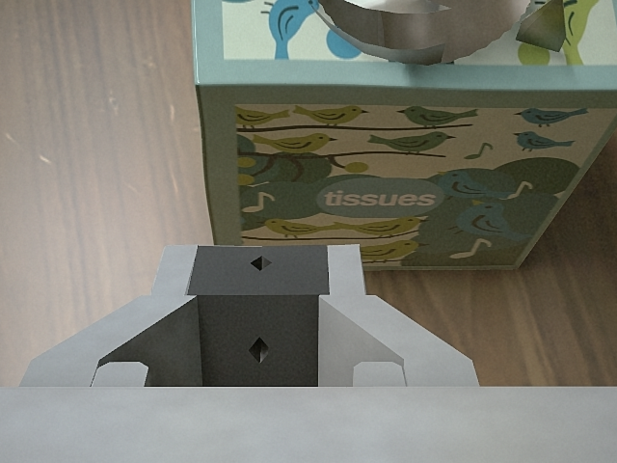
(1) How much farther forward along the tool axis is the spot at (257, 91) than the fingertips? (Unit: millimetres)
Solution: 88
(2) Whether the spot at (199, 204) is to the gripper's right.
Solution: no
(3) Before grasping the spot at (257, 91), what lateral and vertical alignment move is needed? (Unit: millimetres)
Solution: left: 5, then up: 2
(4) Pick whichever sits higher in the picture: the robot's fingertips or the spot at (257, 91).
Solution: the spot at (257, 91)
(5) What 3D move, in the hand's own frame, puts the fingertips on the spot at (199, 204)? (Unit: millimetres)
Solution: left: 34, then down: 76, then forward: 191
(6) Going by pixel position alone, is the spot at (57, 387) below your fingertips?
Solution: yes
